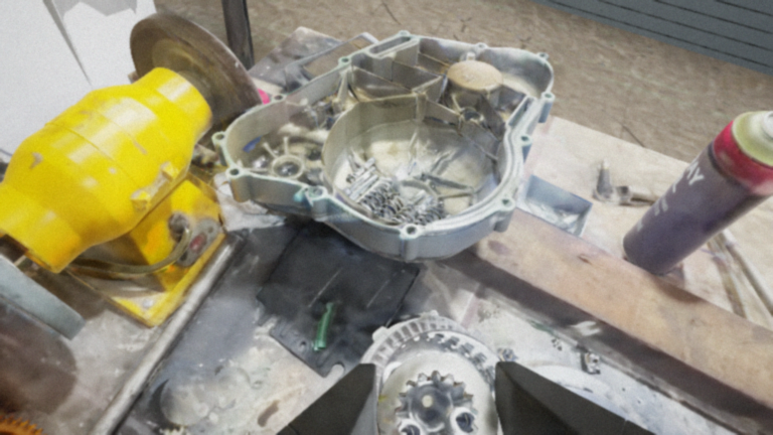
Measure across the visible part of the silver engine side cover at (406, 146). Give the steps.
Physical size ≈ 21.5 cm
Edge pixels: (236, 119), (523, 165)
Size in the image = √((523 - 236)² + (165 - 119)²) = 291 px
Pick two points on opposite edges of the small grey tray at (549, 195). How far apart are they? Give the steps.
Physical size ≈ 6.3 cm
Edge pixels: (521, 189), (587, 220)
Size in the image = √((587 - 521)² + (220 - 189)²) = 73 px
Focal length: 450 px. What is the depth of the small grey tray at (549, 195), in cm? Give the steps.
Depth = focal length · physical size / size in the image = 450 · 6.3 / 73 = 38.8 cm
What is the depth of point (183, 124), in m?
0.34
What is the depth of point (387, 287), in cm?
37.9
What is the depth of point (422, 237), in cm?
27.8
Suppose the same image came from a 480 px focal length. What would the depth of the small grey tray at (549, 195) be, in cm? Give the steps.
Depth = focal length · physical size / size in the image = 480 · 6.3 / 73 = 41.4 cm
